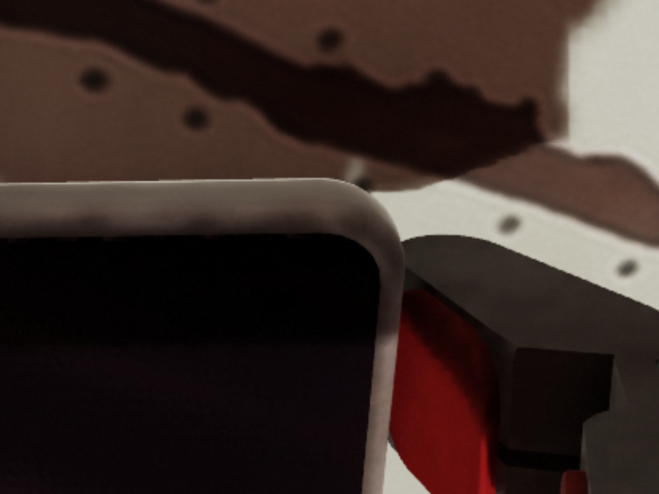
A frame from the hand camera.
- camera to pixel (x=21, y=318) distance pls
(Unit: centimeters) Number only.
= 18.3
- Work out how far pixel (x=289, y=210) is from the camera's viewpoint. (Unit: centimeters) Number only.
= 17.9
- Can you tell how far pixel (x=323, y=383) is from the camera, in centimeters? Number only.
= 19.7
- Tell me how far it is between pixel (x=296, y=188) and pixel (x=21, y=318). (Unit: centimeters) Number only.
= 4.6
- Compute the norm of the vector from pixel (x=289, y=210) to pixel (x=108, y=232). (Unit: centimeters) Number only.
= 2.7
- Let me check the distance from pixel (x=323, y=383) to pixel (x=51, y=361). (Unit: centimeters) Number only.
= 4.3
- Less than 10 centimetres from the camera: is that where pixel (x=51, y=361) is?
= no
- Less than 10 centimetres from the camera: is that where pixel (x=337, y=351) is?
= no
